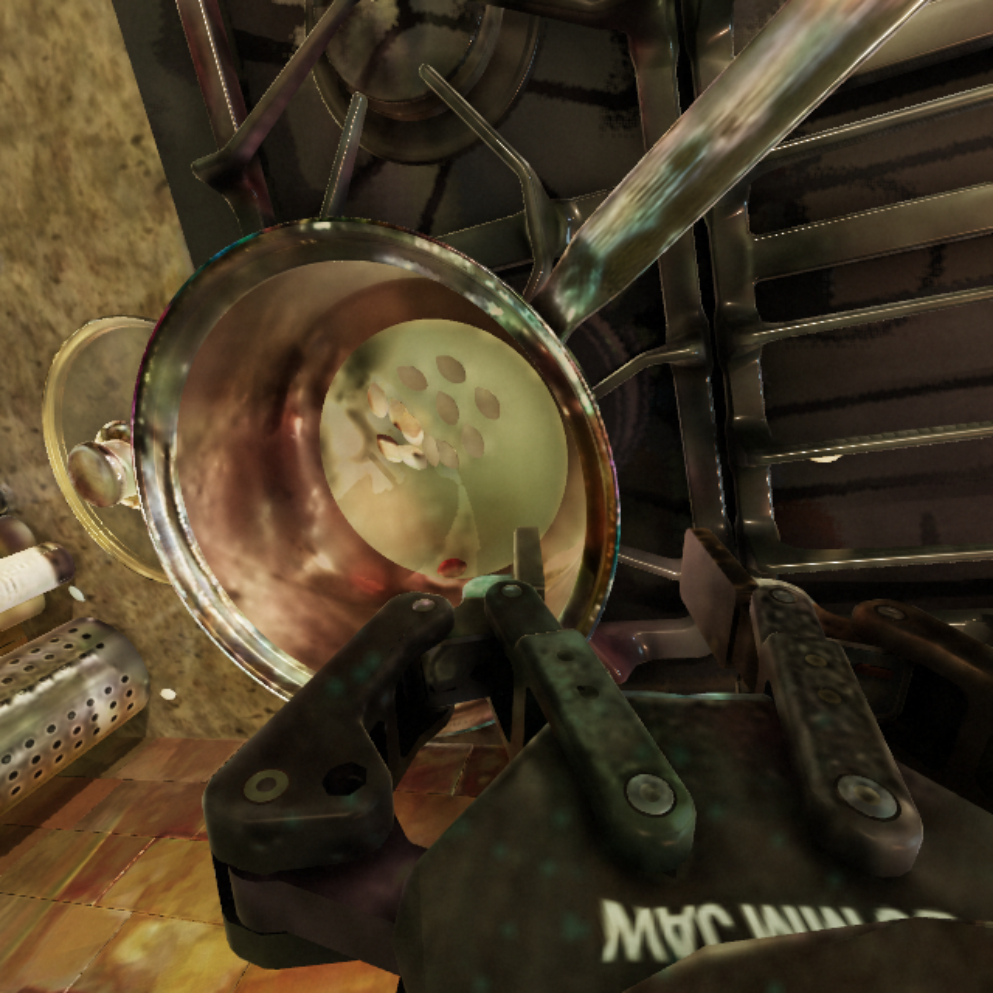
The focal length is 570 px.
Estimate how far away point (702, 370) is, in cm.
26.2
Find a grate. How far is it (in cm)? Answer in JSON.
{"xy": [796, 249], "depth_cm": 24.1}
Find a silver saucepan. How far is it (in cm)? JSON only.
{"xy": [239, 491], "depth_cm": 25.8}
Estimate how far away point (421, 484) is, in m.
0.279
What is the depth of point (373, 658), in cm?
9.9
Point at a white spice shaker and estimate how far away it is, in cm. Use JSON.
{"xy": [25, 577], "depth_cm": 43.1}
